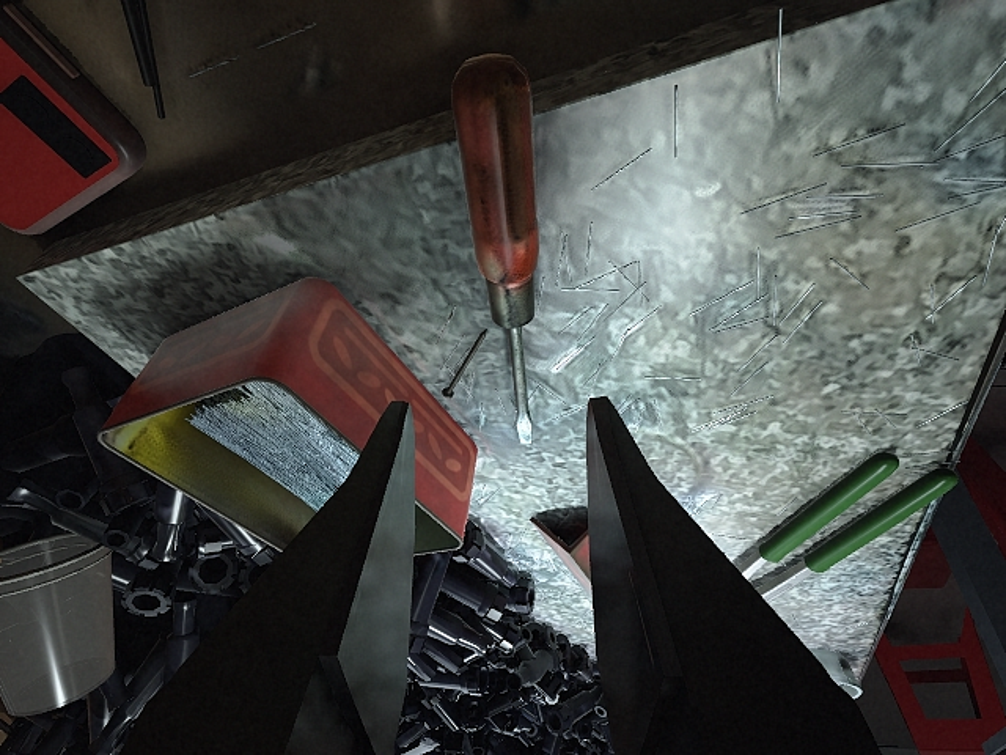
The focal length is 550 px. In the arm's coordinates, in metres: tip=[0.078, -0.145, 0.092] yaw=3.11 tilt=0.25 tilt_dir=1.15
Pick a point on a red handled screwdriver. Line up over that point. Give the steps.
Red handled screwdriver: at (513, 228)
Going straight down, the gripper lands at: (520, 291)
Offset right in the image ≈ -0.002 m
Offset up in the image ≈ 0.025 m
Image right, in the arm's axes = (cos(yaw), sin(yaw)) = (cos(3.11), sin(3.11)) = (-1.000, 0.032)
Image up, in the arm's axes = (-sin(yaw), cos(yaw)) = (-0.032, -1.000)
Move = offset right × image right + offset up × image up = -0.002 × (-1.000, 0.032) + 0.025 × (-0.032, -1.000) = (0.001, -0.025) m
Goal = tip + move = (0.078, -0.145) + (0.001, -0.025) = (0.079, -0.170) m
Distance to move = √(0.001² + (-0.025)²) = 0.025 m
Lined up before the move (within 0.02 m)? 0.025 ≥ 0.02, so no
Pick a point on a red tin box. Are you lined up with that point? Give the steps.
Red tin box: at (313, 353)
Going straight down, the gripper lands at: (520, 291)
Offset right in the image ≈ -0.068 m
Offset up in the image ≈ -0.018 m
Image right, in the arm's axes = (cos(yaw), sin(yaw)) = (cos(3.11), sin(3.11)) = (-1.000, 0.032)
Image up, in the arm's axes = (-sin(yaw), cos(yaw)) = (-0.032, -1.000)
Move = offset right × image right + offset up × image up = -0.068 × (-1.000, 0.032) + (-0.018) × (-0.032, -1.000) = (0.069, 0.016) m
Goal = tip + move = (0.078, -0.145) + (0.069, 0.016) = (0.147, -0.129) m
Distance to move = √(0.069² + 0.016²) = 0.071 m
Lined up (within 0.02 m)? 0.071 ≥ 0.02, so no
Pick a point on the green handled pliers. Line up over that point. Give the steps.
Green handled pliers: at (920, 491)
Going straight down, the gripper lands at: (520, 291)
Offset right in the image ≈ 0.190 m
Offset up in the image ≈ -0.113 m
Image right, in the arm's axes = (cos(yaw), sin(yaw)) = (cos(3.11), sin(3.11)) = (-1.000, 0.032)
Image up, in the arm's axes = (-sin(yaw), cos(yaw)) = (-0.032, -1.000)
Move = offset right × image right + offset up × image up = 0.190 × (-1.000, 0.032) + (-0.113) × (-0.032, -1.000) = (-0.186, 0.119) m
Goal = tip + move = (0.078, -0.145) + (-0.186, 0.119) = (-0.108, -0.026) m
Distance to move = √((-0.186)² + 0.119²) = 0.221 m
Lined up before the move (within 0.02 m)? 0.221 ≥ 0.02, so no
